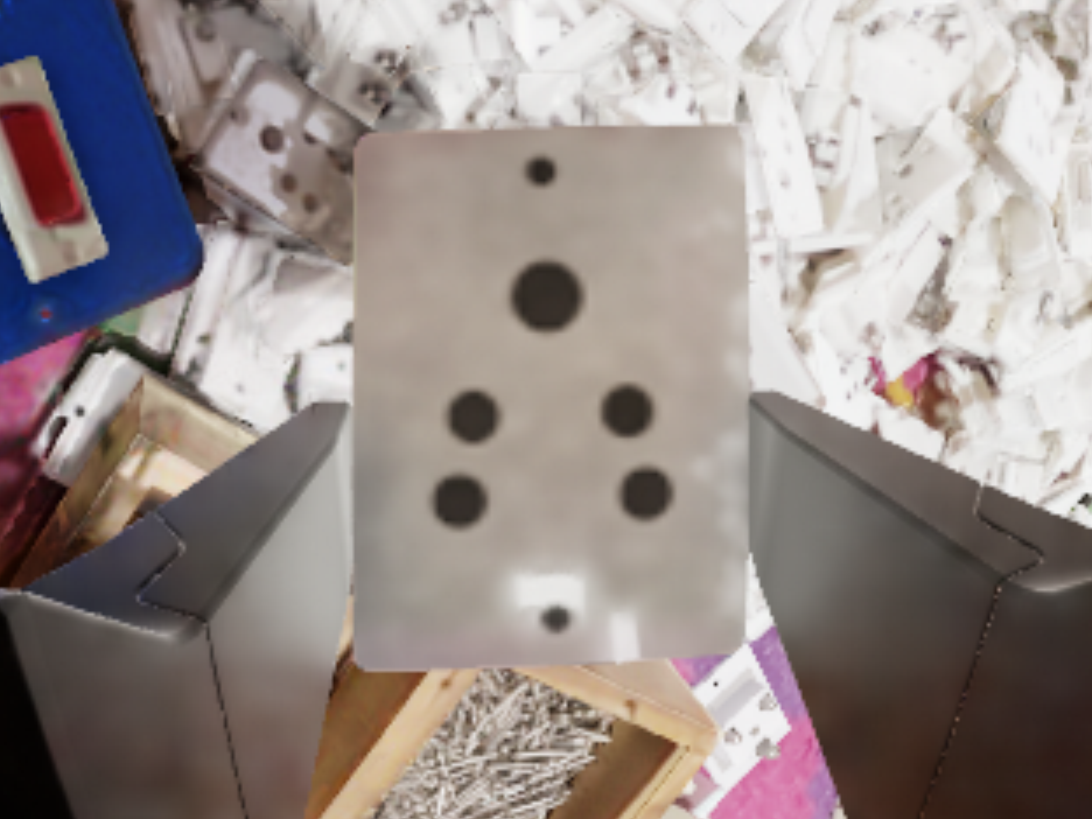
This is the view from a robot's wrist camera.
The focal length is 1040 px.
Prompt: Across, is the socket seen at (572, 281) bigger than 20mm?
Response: yes

